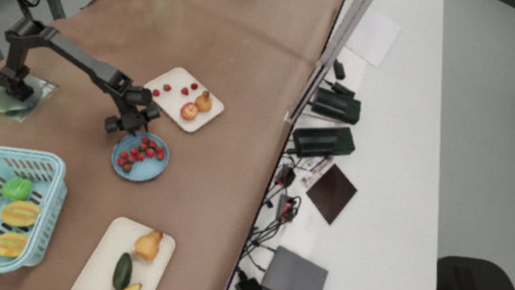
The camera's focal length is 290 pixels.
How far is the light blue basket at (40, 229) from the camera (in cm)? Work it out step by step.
Real size ≈ 34.2 cm
Opposite edges: (14, 147), (14, 270)
Size in pixels = 270 - 147 = 123 px
Distance from the camera = focal length * real size / size in pixels = 290 * 34.2 / 123 = 80.6 cm
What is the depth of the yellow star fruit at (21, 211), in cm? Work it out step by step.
Real size ≈ 7.6 cm
Opposite edges: (20, 225), (22, 200)
Size in pixels = sqrt((22 - 20)^2 + (225 - 200)^2) = 25 px
Distance from the camera = focal length * real size / size in pixels = 290 * 7.6 / 25 = 88.2 cm
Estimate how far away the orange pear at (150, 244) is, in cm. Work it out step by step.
Real size ≈ 7.5 cm
Opposite edges: (137, 238), (158, 249)
Size in pixels = sqrt((158 - 137)^2 + (249 - 238)^2) = 24 px
Distance from the camera = focal length * real size / size in pixels = 290 * 7.5 / 24 = 90.6 cm
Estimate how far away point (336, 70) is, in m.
1.607
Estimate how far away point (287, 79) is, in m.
1.511
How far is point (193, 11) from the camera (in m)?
1.598
